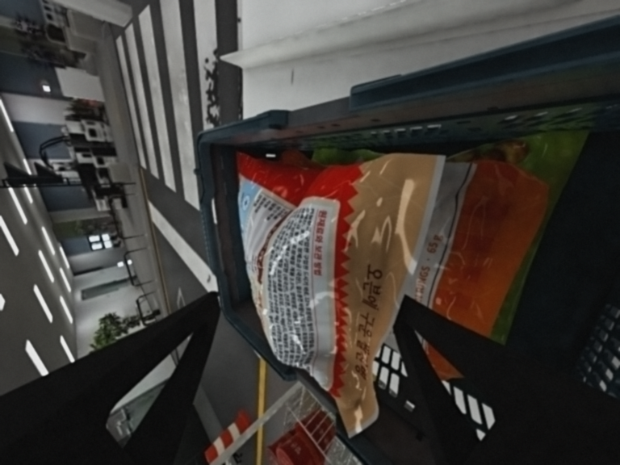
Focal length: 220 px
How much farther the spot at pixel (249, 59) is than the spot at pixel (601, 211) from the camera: 0.191 m.
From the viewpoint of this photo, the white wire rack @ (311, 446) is 0.596 m away.
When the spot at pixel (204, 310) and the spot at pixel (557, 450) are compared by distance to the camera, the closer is the spot at pixel (557, 450).
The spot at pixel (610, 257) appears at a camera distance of 0.147 m.
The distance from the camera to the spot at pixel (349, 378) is 0.134 m.
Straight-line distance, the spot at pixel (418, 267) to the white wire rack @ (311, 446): 0.730 m.
